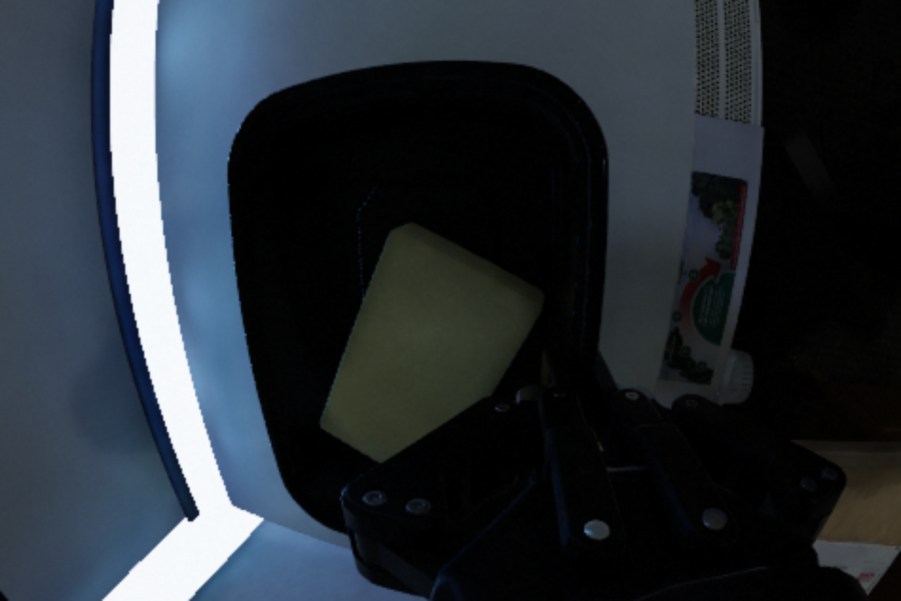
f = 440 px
tool tip to the pale yellow sponge - 2 in
